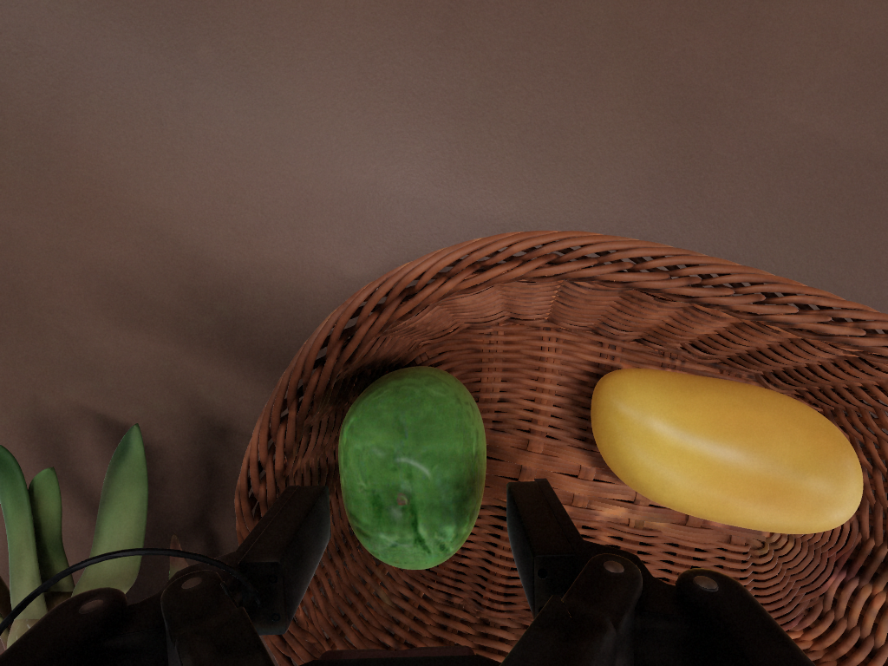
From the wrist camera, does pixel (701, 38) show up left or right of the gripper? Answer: Right!
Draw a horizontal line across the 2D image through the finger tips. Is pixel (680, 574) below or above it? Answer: In the 2D image, pixel (680, 574) is below the finger tips.
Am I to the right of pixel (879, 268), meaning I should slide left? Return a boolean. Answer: False
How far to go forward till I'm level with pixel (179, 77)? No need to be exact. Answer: Roughly 6 cm.
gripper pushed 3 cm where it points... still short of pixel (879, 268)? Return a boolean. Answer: True
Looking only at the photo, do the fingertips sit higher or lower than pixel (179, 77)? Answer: In the photo, the fingertips appear lower than pixel (179, 77).
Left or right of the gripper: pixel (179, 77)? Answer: Left, no doubt.
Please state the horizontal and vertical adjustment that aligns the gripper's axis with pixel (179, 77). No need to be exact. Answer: Move the gripper 13 cm left and 19 cm up.
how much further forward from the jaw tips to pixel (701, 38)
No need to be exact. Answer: Around 6 cm forward.
